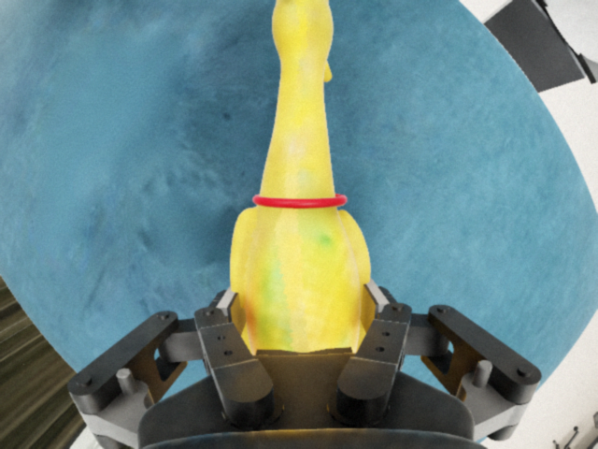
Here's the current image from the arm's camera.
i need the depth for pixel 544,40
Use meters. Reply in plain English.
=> The depth of pixel 544,40 is 0.214 m.
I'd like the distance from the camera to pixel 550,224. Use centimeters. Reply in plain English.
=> Seen from the camera, pixel 550,224 lies at a depth of 21.9 cm.
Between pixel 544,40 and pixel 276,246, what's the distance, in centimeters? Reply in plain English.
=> The direct distance between pixel 544,40 and pixel 276,246 works out to 43.9 cm.
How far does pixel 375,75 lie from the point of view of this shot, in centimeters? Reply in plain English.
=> Looking through the camera, pixel 375,75 is about 20.1 cm away.
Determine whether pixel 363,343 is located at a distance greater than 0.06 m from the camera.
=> yes
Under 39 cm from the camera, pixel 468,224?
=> yes
